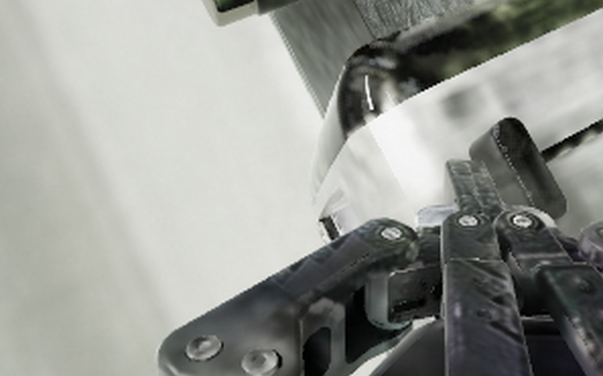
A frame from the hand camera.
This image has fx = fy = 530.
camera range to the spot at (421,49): 19.4 cm.
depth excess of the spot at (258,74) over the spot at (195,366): 54.8 cm.
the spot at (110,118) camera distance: 61.5 cm.
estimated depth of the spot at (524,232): 11.4 cm.
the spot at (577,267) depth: 9.5 cm.
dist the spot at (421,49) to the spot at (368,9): 44.6 cm.
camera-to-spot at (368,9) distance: 60.9 cm.
